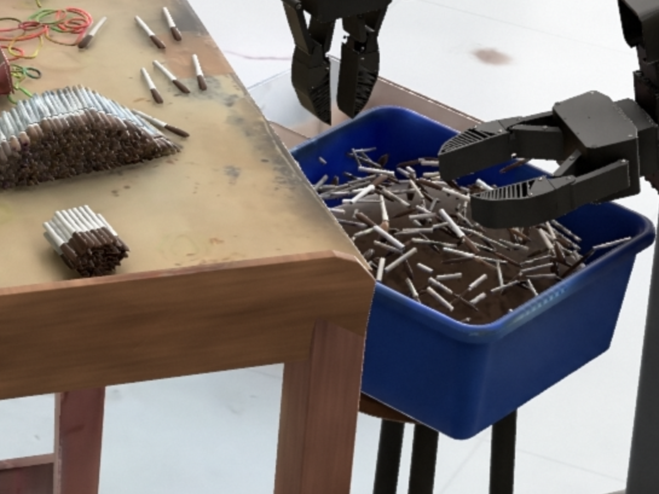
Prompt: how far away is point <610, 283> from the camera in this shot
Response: Close to 9.4ft.

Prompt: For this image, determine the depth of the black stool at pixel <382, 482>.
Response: 10.2ft from the camera.

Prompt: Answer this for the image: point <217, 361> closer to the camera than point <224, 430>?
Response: Yes

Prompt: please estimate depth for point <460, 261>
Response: Somewhere near 9.3ft.

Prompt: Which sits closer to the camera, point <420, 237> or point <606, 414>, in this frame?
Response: I'd say point <420, 237>.

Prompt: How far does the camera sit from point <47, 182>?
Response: 8.8ft from the camera.

